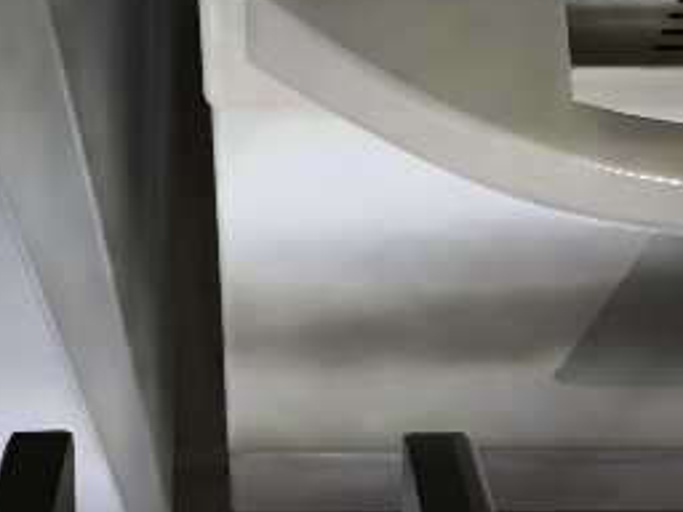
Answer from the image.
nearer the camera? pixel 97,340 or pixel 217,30 Closer: pixel 217,30
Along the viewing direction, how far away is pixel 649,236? Looks like 552 mm.
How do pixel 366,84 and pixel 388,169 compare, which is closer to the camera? That would be pixel 366,84.
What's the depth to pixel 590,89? Somewhere near 431 mm.
